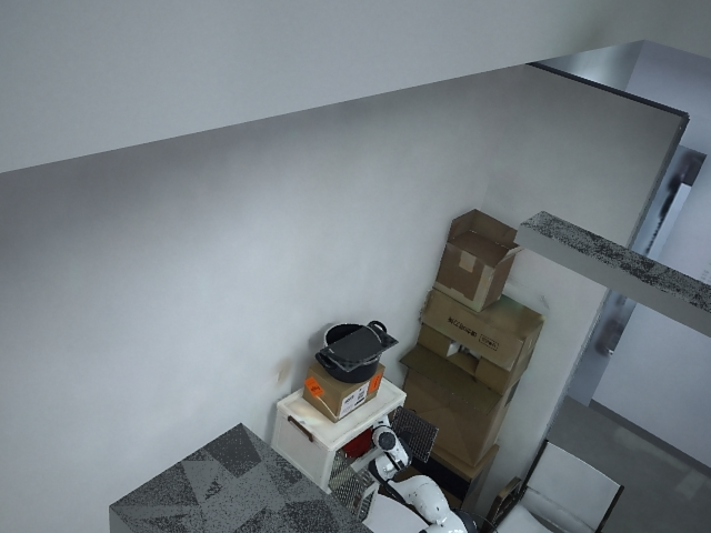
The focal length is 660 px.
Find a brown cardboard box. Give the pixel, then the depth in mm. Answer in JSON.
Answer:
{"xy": [327, 401], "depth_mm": 2530}

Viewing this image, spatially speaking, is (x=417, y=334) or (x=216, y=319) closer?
(x=216, y=319)

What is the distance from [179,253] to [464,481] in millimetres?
2321

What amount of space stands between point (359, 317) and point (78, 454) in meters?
1.324

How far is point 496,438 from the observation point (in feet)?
12.074

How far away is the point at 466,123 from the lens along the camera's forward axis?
9.303 feet

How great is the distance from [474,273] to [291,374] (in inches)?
41.36

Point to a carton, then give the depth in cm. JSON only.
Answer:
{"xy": [473, 263], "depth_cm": 313.5}

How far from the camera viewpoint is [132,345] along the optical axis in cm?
184.1

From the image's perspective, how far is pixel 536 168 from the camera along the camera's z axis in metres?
3.141

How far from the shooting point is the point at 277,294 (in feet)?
7.515

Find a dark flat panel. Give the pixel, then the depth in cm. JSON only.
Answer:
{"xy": [360, 347], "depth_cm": 252.6}

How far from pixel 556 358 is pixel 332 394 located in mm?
1433

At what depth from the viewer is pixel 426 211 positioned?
2.920 metres

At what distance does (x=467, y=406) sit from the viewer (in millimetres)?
3447

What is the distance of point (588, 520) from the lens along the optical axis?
3500 mm

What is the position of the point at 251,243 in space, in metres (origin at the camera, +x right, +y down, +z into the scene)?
(-0.322, -0.071, 2.049)

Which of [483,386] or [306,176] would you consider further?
[483,386]

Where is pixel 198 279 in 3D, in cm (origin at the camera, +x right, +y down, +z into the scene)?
(-45.9, 3.7, 192.9)

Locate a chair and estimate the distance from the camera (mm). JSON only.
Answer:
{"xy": [582, 502], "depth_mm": 3511}

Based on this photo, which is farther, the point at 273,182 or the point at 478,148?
the point at 478,148
